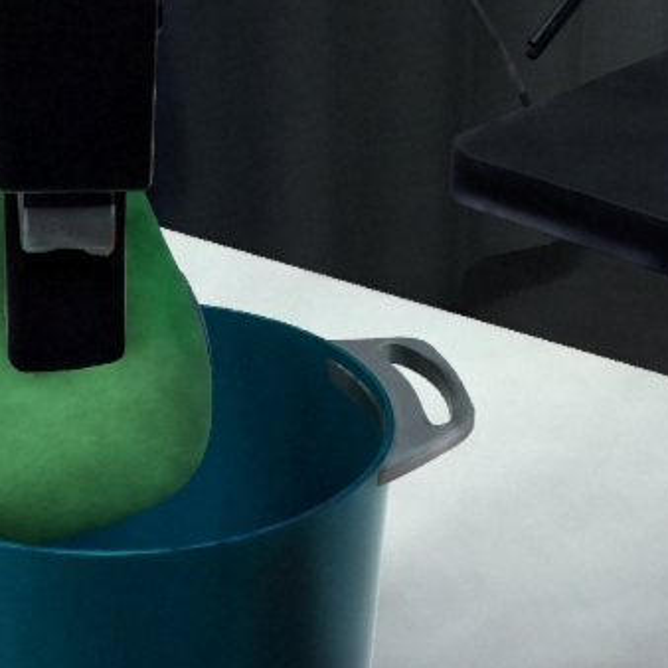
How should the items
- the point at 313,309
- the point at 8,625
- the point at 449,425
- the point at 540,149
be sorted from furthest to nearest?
the point at 540,149, the point at 313,309, the point at 449,425, the point at 8,625

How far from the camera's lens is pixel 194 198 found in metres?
1.974

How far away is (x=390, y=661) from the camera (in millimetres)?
520

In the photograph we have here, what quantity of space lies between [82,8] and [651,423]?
1.064ft

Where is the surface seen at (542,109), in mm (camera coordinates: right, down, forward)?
(78, -84, 821)

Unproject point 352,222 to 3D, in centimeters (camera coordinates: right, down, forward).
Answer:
(2.0, -11.6, 228.2)

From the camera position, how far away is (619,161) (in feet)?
2.544

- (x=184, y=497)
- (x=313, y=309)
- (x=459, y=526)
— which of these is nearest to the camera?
(x=184, y=497)

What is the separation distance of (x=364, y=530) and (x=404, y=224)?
1.891 meters

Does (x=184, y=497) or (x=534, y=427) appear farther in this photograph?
(x=534, y=427)

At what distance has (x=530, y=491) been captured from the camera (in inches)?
23.45

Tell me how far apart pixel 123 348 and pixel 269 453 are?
100 mm

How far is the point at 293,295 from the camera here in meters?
0.708

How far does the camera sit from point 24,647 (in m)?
0.414

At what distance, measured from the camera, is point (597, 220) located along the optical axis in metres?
0.747

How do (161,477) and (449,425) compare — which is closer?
(161,477)

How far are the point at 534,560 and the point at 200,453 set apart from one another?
0.158 metres

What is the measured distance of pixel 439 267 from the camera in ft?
7.794

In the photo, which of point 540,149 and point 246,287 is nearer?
point 246,287

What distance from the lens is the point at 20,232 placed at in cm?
39.6

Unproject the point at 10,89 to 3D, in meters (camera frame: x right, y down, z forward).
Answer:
(-0.052, -0.039, 0.355)

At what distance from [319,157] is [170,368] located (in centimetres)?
171.7

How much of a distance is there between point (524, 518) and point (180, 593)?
19.0 cm
